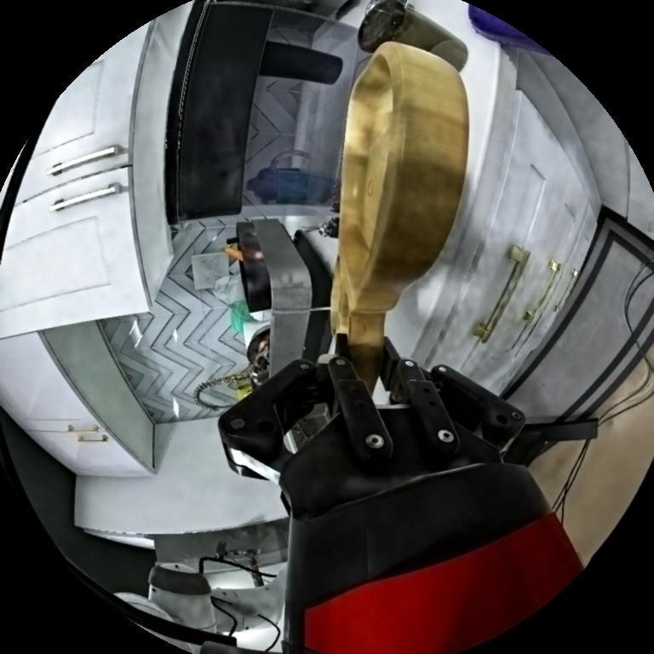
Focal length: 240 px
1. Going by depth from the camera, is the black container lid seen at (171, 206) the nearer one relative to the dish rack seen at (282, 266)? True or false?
true
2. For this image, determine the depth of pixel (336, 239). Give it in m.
0.42
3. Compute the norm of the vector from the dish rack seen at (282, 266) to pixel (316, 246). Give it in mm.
166
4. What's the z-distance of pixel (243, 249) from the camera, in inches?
16
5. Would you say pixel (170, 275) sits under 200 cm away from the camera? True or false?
true
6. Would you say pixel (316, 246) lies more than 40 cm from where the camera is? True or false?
true
